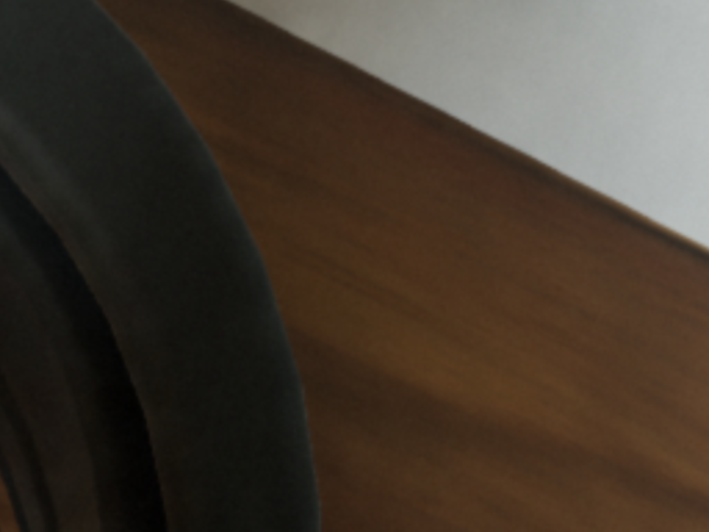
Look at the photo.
(1) depth from camera for the spot at 48,458
(Unit: cm)
Solution: about 15.5 cm
(2) Estimate how far from the lens the spot at 137,98 is. (Unit: cm)
Solution: about 14.4 cm
(3) What's the z-distance of the spot at 414,516 from the camera? (Unit: cm)
Solution: about 43.1 cm
(4) The spot at 184,65 or the spot at 173,223: which one is nearer the camera?
Solution: the spot at 173,223
(5) So how far away from us is the spot at 383,120 in this picture? (Unit: cm)
Solution: about 47.0 cm
(6) Tell me the distance from the camera to the spot at 84,278. (Unit: cm)
Solution: about 14.2 cm
